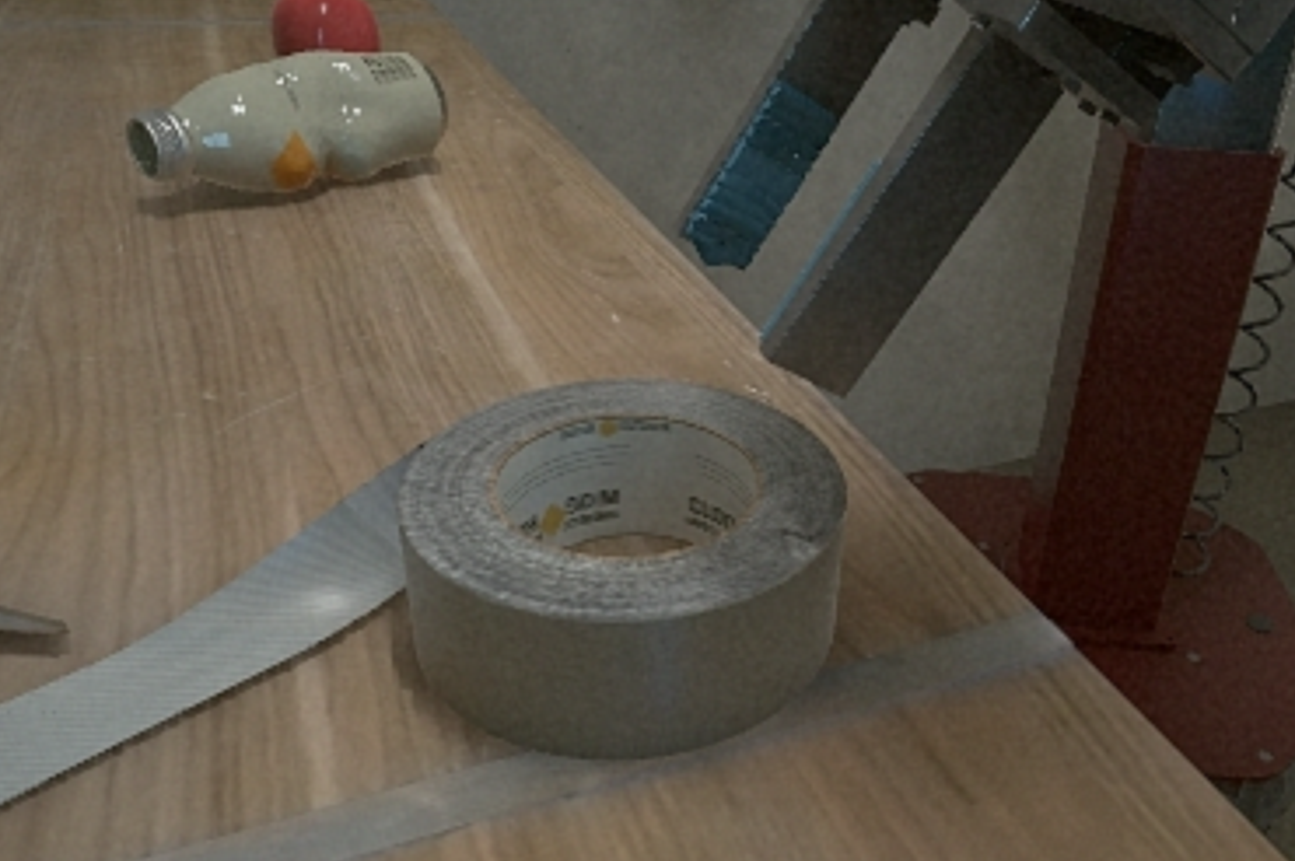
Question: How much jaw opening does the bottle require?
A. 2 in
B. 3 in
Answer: B

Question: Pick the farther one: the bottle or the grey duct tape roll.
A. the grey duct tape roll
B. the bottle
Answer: B

